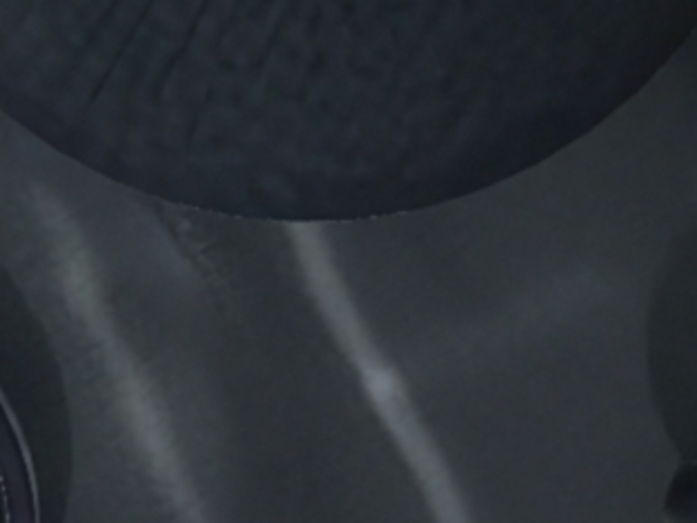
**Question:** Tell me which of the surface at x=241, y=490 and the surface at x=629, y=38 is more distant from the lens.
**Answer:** surface at x=241, y=490

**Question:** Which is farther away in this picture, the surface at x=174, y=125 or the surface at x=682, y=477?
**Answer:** surface at x=682, y=477

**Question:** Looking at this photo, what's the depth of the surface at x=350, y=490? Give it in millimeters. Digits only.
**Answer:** 175

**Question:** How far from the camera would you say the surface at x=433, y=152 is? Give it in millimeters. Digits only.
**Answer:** 84

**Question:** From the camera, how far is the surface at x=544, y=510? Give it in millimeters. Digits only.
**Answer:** 177

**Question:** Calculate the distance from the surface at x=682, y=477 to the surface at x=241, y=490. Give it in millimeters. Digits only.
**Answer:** 54

